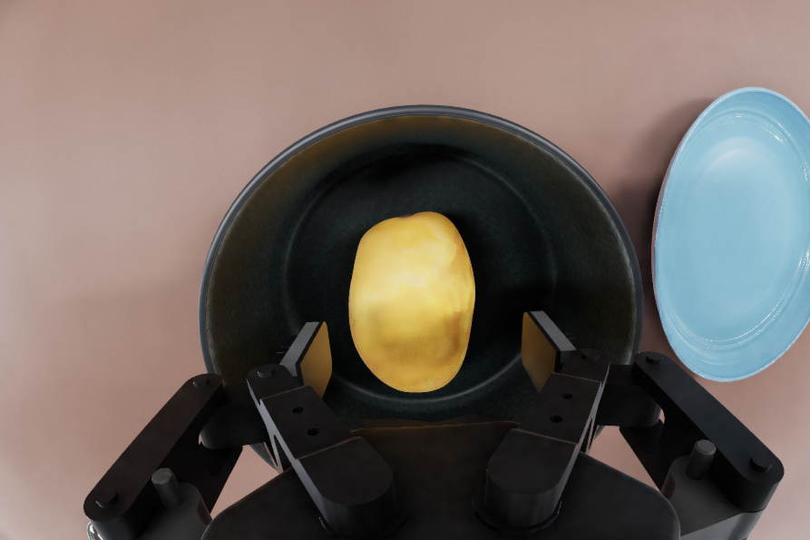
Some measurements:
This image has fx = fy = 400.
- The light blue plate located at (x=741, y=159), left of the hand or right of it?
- right
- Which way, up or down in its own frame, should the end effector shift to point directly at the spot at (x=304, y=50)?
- up
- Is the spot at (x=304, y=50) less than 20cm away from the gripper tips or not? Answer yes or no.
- yes
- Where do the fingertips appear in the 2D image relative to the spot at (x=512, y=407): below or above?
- above
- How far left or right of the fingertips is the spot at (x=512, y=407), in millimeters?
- 50mm to the right
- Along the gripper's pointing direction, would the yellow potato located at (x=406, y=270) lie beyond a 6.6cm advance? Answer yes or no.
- no
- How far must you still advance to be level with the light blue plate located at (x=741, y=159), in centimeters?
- about 7.0cm
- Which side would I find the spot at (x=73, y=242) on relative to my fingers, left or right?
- left
